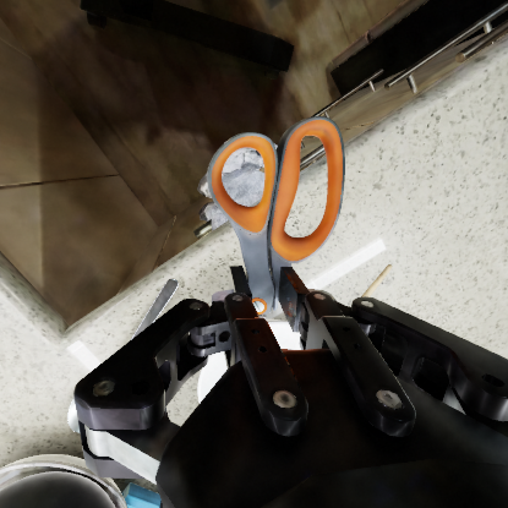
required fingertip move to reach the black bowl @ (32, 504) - 8 inches to the left, 9 inches down and 1 inch forward.
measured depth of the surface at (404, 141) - 10 inches.
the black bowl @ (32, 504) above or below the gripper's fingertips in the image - Below.
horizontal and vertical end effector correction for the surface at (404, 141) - 6 inches to the right and 3 inches up.
